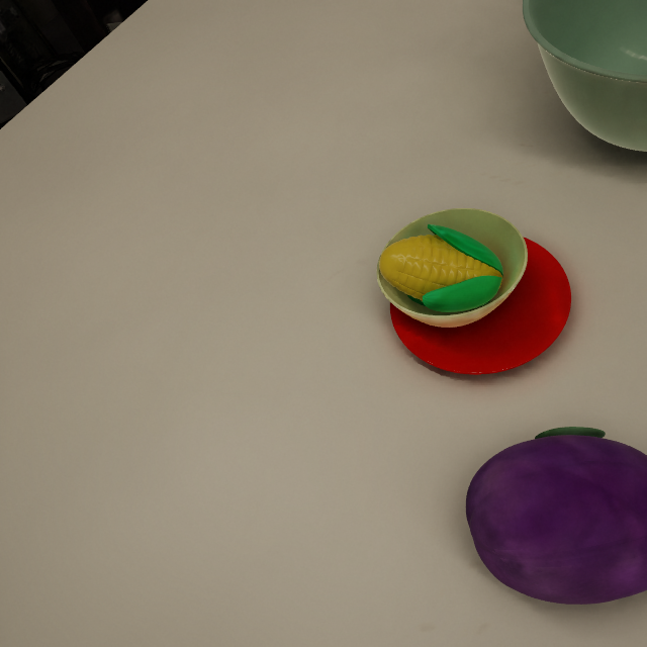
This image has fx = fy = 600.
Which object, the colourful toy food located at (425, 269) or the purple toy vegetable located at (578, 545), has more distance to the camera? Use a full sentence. Comparing the colourful toy food located at (425, 269) with the purple toy vegetable located at (578, 545), the object at greater depth is the colourful toy food.
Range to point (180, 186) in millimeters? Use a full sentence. From the viewpoint of this photo, point (180, 186) is 494 mm away.
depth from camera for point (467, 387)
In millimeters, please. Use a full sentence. The camera sees point (467, 387) at a depth of 332 mm.
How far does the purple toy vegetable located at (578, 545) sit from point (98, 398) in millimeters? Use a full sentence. The segment joining point (98, 398) and the purple toy vegetable located at (578, 545) has a length of 301 mm.
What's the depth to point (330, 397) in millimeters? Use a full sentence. From the lens, point (330, 397) is about 351 mm away.
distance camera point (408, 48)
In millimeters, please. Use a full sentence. The range from the camera to point (408, 48) is 510 mm.
